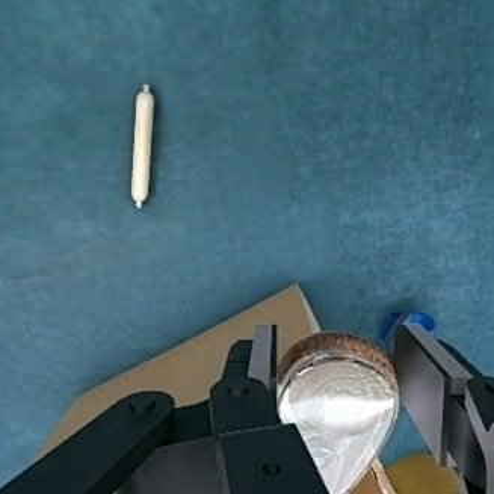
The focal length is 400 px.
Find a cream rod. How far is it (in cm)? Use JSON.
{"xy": [145, 124], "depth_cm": 31.7}
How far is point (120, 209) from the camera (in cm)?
33.9
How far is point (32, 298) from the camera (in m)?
0.347
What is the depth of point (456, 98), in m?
0.348
